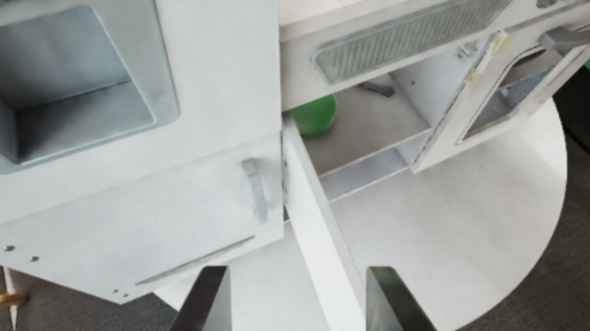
<question>Checking: how far is point column 161, row 6 from my camera right now, in mm?</question>
<answer>162</answer>
<question>Checking: how far is point column 403, row 154 from my camera right now, in mm?</question>
<answer>603</answer>
<question>Checking: how far is point column 79, row 101 from my camera right now, in mm?</question>
<answer>226</answer>
<question>Checking: how far is point column 381, row 290 from my camera right now, in mm?</question>
<answer>70</answer>
<question>Checking: how far is point column 158, row 120 from my camera right now, in mm?</question>
<answer>220</answer>
<question>Checking: how far is point column 212, row 239 from my camera right now, in mm?</question>
<answer>429</answer>
